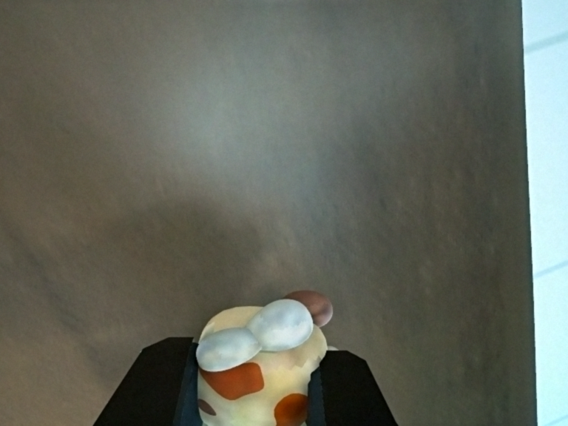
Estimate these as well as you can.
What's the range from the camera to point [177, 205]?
167mm
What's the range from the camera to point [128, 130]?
154mm
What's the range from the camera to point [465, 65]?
176mm
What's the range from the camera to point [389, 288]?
204mm
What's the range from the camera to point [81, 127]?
150mm
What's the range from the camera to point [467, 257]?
209mm
